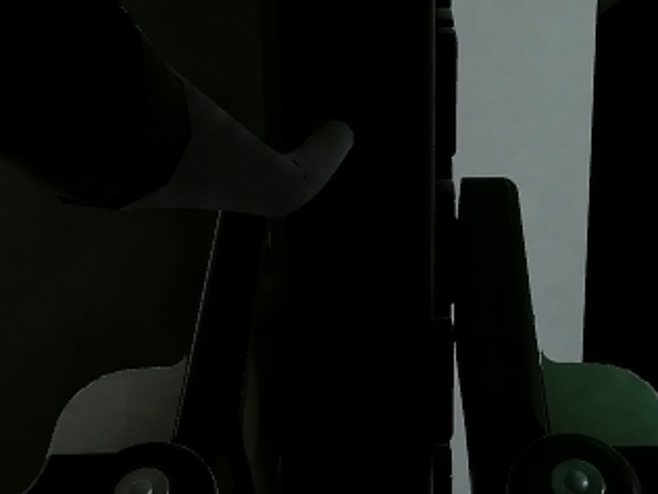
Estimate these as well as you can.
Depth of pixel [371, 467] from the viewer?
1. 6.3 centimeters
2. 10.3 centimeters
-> 2
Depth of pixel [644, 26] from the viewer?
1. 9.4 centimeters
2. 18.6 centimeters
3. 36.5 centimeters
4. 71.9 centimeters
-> 4
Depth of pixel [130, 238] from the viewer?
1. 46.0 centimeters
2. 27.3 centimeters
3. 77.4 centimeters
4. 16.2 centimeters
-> 4
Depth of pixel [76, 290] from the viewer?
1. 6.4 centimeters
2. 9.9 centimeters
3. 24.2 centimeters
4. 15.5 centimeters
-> 4
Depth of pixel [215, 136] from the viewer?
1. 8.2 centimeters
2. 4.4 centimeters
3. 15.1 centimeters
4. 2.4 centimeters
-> 4
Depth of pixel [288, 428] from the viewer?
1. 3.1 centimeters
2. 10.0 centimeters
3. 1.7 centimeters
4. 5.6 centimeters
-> 2
